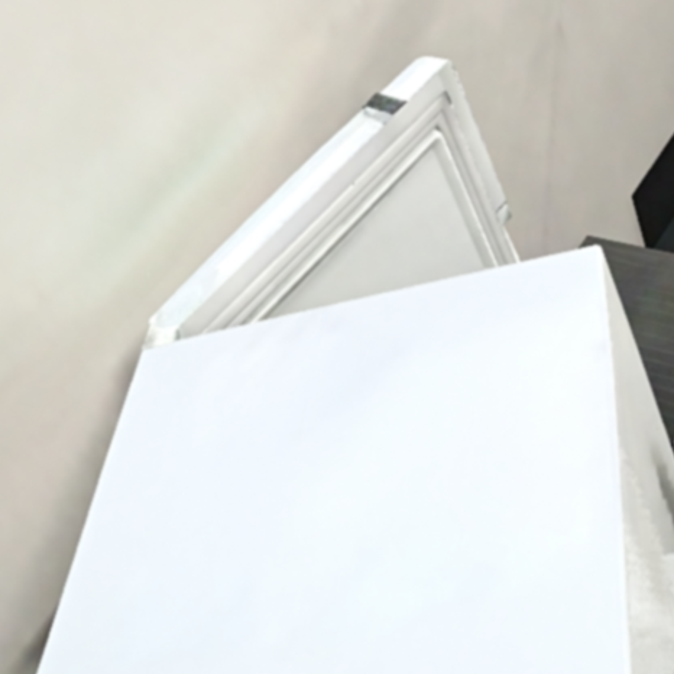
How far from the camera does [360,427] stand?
26.98 inches

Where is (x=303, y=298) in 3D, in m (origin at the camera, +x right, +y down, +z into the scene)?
(-0.027, -0.031, 0.905)

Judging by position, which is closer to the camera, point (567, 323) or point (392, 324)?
point (567, 323)

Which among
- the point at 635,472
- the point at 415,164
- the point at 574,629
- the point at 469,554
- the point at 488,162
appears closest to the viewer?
the point at 574,629

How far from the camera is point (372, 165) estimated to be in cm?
91.1

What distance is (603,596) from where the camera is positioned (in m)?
0.544

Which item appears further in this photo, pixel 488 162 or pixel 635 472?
pixel 488 162

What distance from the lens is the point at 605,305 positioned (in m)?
0.676

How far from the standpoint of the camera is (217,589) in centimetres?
64.2

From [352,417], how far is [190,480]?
0.111 m

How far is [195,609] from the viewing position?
2.094 feet

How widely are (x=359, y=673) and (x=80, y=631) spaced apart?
0.615 ft

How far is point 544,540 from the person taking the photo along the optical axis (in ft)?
1.899

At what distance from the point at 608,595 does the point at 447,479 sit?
0.120 meters

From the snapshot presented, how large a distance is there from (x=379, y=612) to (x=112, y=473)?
0.240 metres

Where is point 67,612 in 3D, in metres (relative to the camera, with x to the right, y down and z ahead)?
(-0.161, 0.165, 0.677)

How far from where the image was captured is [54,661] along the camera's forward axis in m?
0.654

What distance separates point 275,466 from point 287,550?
66mm

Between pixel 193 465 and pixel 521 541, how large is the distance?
0.767ft

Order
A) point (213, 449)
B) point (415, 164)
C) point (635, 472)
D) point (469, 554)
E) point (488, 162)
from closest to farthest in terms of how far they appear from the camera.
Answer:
point (469, 554), point (635, 472), point (213, 449), point (415, 164), point (488, 162)

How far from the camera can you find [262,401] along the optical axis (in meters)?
0.737

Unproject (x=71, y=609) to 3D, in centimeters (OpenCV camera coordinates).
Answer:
(-15.9, 16.3, 67.7)

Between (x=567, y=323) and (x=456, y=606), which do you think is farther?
(x=567, y=323)
